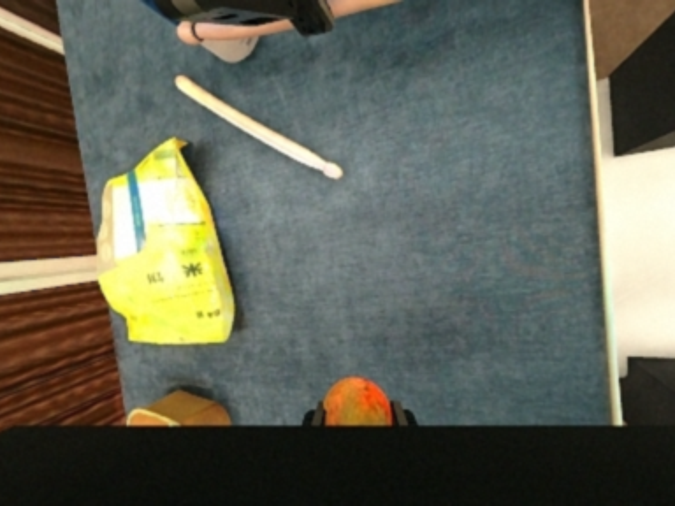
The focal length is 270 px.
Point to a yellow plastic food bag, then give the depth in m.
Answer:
[155, 218], 0.308 m

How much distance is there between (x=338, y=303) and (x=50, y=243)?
0.67m

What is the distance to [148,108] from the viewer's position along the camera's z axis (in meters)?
0.37

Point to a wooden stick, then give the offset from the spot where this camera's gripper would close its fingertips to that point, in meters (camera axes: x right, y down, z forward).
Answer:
[327, 167], offset (-0.022, -0.190, 0.088)

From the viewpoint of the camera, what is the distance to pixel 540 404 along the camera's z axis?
21.1 centimetres

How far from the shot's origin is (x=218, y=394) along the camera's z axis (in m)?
0.37

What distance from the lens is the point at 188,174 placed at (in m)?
0.32

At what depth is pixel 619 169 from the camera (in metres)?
0.43

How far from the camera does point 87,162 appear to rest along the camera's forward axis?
438 mm

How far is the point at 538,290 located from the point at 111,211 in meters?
0.48

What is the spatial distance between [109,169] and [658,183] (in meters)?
0.87

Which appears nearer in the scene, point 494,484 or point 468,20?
point 494,484

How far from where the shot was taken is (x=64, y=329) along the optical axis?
0.60m

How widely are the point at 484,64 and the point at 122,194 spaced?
411 millimetres

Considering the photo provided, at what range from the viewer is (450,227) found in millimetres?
229

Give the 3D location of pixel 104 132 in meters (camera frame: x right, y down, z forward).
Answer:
(-0.328, -0.173, 0.414)

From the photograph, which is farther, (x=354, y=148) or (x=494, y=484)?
(x=354, y=148)

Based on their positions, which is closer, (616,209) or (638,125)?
(638,125)

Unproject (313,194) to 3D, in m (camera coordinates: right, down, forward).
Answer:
(-0.020, -0.062, 0.283)
